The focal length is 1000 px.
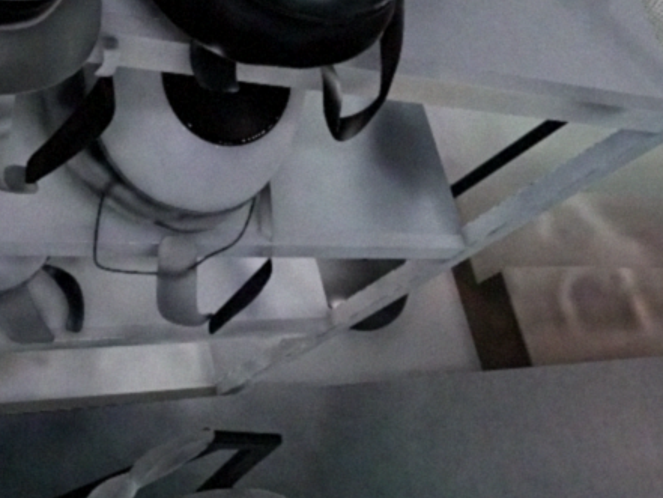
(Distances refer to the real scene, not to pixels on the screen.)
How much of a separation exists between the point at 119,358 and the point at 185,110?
108.5 centimetres

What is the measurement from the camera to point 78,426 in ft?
6.297

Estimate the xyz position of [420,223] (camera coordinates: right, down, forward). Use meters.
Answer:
(0.140, -0.042, 1.616)

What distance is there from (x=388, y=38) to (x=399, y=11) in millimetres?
29

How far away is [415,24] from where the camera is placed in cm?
108.7

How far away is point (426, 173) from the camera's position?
1677 millimetres

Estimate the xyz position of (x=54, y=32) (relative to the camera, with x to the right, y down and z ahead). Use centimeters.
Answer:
(-21.3, -16.7, 75.0)

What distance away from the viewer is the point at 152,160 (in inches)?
46.60

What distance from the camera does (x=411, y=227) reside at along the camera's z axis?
5.246 feet

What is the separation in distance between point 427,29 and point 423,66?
5.7 centimetres

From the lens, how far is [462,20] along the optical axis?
3.750ft

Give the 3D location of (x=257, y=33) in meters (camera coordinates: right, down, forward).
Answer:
(-0.065, -0.189, 0.868)

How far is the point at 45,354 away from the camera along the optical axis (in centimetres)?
203.7

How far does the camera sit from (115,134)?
1.179 metres

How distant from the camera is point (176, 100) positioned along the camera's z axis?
116.4cm
